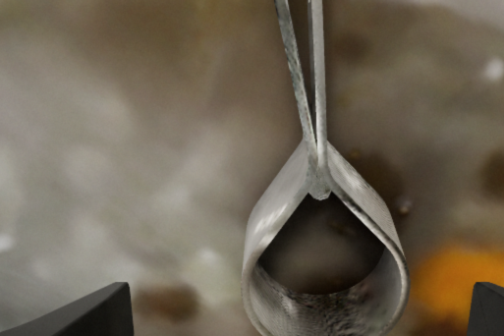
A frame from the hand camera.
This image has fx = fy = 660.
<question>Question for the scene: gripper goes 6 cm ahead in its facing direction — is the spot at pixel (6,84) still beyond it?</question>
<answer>No.</answer>
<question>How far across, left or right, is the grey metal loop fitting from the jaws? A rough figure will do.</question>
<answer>Right by 2 cm.</answer>
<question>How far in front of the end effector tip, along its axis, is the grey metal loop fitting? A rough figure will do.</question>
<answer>3 cm.</answer>
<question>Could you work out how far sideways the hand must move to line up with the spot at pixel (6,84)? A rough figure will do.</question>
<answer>Left by 7 cm.</answer>
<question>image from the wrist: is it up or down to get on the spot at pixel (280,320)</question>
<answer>Down.</answer>
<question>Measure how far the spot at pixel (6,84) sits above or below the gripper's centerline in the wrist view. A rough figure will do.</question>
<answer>Up by 4 cm.</answer>
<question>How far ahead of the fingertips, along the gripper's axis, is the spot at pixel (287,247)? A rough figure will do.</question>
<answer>4 cm.</answer>
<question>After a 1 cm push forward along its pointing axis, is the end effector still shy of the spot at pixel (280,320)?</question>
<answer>Yes.</answer>
